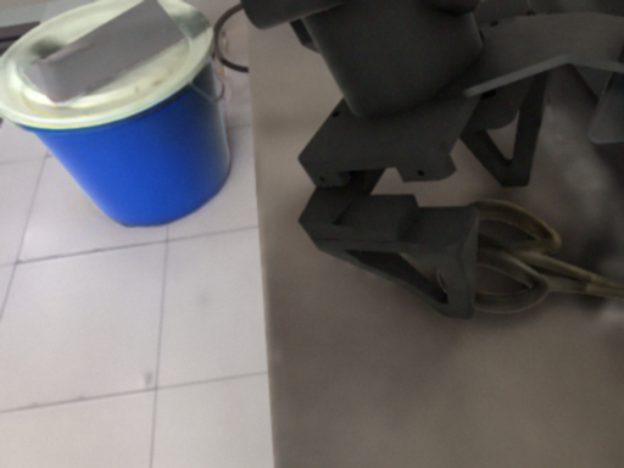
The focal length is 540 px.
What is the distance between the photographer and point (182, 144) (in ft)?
4.156

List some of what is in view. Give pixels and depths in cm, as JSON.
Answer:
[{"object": "scissors", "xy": [503, 211], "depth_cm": 27.7}, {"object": "long grey block", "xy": [156, 29], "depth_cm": 124.9}]

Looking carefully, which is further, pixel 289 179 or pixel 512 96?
pixel 289 179

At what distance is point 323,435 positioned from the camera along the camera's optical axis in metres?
0.230

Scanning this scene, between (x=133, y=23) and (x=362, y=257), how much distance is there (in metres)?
1.255

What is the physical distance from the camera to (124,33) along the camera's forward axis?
125.5cm

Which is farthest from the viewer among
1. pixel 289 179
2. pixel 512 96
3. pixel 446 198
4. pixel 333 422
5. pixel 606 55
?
pixel 289 179

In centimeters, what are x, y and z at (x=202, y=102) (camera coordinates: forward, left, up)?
(126.4, 25.6, 30.8)

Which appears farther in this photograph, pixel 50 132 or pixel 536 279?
pixel 50 132

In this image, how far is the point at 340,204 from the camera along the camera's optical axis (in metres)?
0.212

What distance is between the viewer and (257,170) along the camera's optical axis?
33.3 centimetres

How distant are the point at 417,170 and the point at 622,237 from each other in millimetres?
156

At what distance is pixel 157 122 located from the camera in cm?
117.5

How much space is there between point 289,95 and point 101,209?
119.3 centimetres

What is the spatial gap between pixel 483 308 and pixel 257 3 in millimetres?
165

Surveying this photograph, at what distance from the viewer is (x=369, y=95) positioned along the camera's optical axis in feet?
0.650

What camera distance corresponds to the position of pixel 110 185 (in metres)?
1.295

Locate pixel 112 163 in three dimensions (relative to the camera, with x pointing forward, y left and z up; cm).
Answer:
(122.3, 45.3, 15.9)
